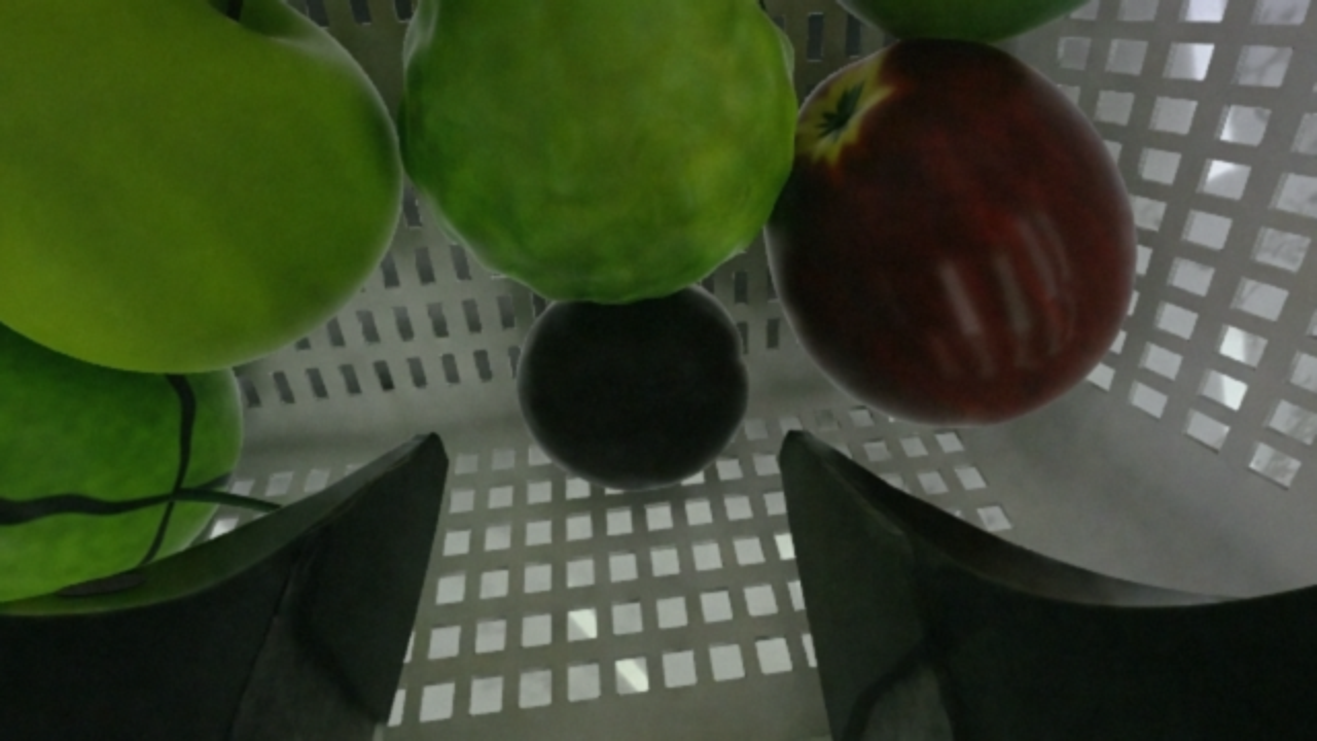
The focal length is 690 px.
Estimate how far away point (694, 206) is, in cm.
11.5
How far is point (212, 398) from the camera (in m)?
0.16
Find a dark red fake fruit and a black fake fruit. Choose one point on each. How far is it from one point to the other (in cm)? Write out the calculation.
Dark red fake fruit: at (986, 215), depth ≈ 11.8 cm
Black fake fruit: at (632, 387), depth ≈ 15.0 cm
Offset in the image plane ≈ 6.9 cm
Depth offset = 15.0 − 11.8 = 3.2 cm
Total distance = √(offset in the image plane² + depth offset²) = √(6.9² + 3.2²) = 7.6 cm
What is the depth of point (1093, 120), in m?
0.16
